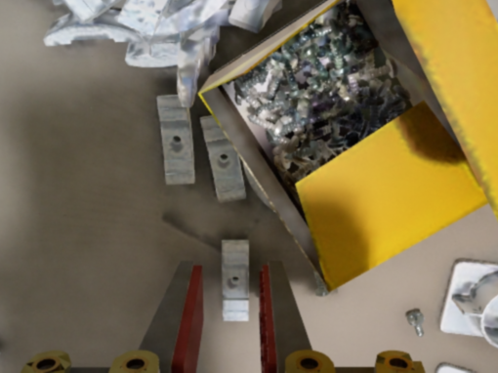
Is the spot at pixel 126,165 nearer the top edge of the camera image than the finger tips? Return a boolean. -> true
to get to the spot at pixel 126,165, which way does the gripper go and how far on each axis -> 36 mm to the left, 42 mm up, 16 mm forward
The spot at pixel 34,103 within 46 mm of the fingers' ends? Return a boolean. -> false
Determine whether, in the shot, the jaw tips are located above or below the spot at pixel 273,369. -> above
